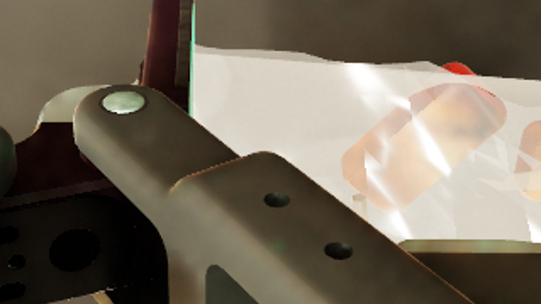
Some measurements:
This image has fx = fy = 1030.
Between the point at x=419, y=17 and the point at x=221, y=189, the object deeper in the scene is the point at x=419, y=17.
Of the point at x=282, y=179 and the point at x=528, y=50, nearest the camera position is the point at x=282, y=179.
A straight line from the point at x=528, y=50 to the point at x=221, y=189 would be 14.5 cm long.
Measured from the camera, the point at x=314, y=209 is 9.4 cm away.
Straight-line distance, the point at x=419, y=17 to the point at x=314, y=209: 13.4 cm.
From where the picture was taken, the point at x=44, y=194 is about 11.3 cm away.
